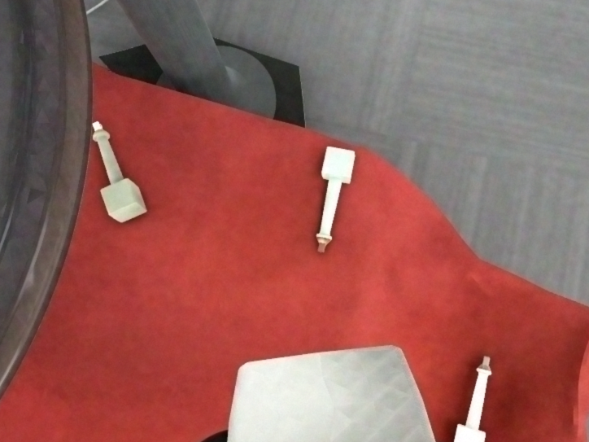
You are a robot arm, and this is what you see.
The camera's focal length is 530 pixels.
| proximity winner the white block-headed rod seen at (474, 440) vs pixel (553, 218) | The white block-headed rod seen at (474, 440) |
| direct distance pixel (551, 243)–the white block-headed rod seen at (474, 440) | 41.9 centimeters |
| pixel (526, 38) depth estimate | 109.4 centimeters |
| less depth (pixel (551, 243) vs pixel (85, 435)) | Pixel (85, 435) |
| proximity winner pixel (45, 161) vs pixel (403, 264) | Pixel (45, 161) |
| estimated depth of pixel (222, 14) | 116.7 centimeters |
